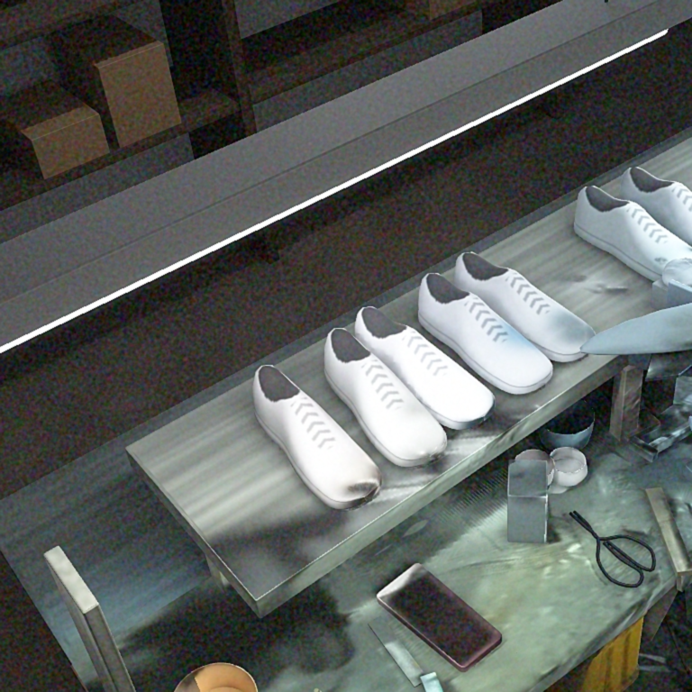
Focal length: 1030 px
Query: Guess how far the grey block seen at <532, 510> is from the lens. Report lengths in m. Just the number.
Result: 1.58
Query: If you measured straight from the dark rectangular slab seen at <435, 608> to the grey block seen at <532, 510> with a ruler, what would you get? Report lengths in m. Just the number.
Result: 0.21
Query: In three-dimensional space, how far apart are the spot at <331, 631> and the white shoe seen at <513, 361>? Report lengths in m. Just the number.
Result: 0.50
